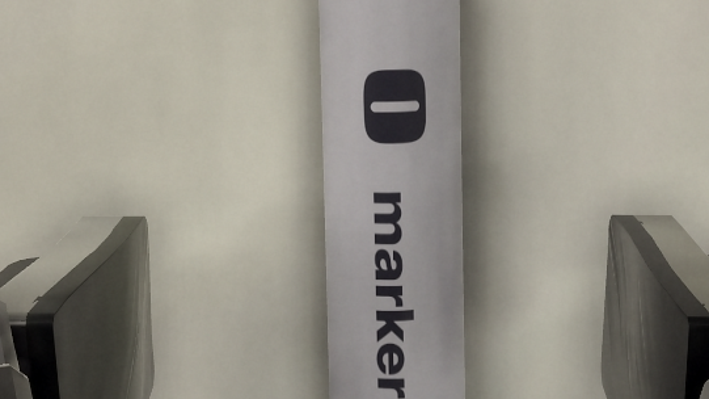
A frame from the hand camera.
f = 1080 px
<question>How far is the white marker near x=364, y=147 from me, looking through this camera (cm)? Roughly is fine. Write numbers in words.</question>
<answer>twelve centimetres</answer>
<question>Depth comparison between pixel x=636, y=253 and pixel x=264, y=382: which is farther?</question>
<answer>pixel x=264, y=382</answer>
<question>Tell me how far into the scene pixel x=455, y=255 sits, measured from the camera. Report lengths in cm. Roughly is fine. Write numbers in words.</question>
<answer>thirteen centimetres</answer>
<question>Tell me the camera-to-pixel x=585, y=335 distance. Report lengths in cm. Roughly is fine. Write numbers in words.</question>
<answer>fourteen centimetres</answer>
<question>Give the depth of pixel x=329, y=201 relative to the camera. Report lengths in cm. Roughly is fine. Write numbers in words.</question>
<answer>thirteen centimetres</answer>
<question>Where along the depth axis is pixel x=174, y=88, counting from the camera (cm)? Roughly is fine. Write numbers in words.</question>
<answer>fourteen centimetres</answer>
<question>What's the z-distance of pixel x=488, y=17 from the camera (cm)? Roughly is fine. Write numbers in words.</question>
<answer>thirteen centimetres</answer>
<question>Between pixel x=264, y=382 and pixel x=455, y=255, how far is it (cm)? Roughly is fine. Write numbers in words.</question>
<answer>four centimetres</answer>
